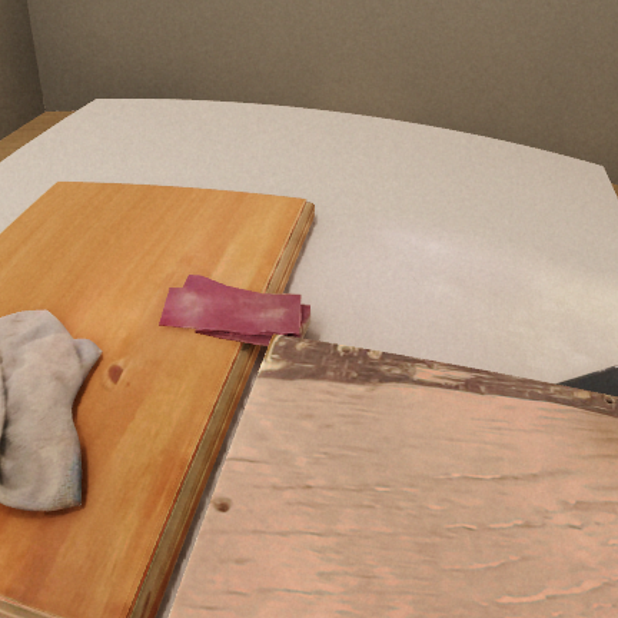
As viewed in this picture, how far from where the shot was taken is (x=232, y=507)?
151mm

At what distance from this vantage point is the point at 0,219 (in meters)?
0.580

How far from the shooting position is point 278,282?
0.458 m

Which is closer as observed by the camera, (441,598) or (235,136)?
(441,598)

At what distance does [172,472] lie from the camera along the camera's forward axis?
302 millimetres

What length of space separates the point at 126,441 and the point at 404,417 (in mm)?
197

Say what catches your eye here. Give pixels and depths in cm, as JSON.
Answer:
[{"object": "grey cloth rag", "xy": [15, 421], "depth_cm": 31.0}, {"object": "purple sandpaper sheets", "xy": [211, 306], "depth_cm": 41.3}, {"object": "orange brown wooden board", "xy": [149, 236], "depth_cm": 49.5}]

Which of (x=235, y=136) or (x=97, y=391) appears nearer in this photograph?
(x=97, y=391)

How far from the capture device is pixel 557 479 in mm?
162

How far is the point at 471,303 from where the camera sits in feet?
1.563

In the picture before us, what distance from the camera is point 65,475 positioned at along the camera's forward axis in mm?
283

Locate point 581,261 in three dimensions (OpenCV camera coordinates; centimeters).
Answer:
(27.3, -5.6, 54.9)

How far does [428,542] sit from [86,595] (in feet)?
0.604

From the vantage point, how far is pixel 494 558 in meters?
0.141

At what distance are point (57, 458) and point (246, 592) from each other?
202 mm

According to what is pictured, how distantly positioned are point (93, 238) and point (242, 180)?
0.201 metres

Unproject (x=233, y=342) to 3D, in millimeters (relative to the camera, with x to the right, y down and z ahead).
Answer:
(-50, 22, 388)

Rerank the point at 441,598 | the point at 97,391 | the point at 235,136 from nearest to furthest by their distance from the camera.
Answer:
the point at 441,598 < the point at 97,391 < the point at 235,136
